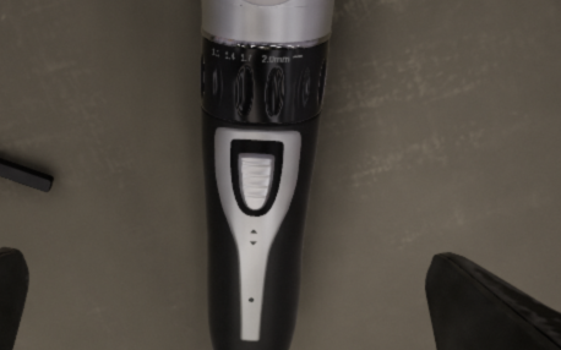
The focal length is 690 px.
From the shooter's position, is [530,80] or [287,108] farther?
[530,80]

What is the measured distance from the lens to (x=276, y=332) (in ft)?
0.74

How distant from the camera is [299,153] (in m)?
0.19

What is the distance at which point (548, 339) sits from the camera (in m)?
0.10

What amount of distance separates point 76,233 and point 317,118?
0.350ft

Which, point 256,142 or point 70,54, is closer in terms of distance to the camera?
point 256,142

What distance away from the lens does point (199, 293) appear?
0.26 metres

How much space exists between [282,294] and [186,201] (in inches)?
2.05

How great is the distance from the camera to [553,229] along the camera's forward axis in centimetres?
25.1

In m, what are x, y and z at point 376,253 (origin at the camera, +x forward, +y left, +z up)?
(0.255, -0.035, -0.029)

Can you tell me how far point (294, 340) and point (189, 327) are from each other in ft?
0.14

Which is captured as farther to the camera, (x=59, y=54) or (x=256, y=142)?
(x=59, y=54)

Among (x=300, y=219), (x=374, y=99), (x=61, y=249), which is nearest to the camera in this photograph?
(x=300, y=219)

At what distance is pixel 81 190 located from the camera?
0.24m

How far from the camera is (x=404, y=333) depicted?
0.27m

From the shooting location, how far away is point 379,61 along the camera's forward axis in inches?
8.79

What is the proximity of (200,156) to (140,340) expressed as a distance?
0.09 metres

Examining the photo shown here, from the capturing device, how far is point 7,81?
0.736 feet

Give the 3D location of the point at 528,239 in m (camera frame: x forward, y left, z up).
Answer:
(0.253, -0.089, -0.023)

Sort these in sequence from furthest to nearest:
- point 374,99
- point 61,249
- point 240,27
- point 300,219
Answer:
1. point 61,249
2. point 374,99
3. point 300,219
4. point 240,27

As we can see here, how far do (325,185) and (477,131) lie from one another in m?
0.05

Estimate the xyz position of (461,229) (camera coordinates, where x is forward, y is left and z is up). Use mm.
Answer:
(251, -65, -20)

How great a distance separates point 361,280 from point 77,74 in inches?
4.97
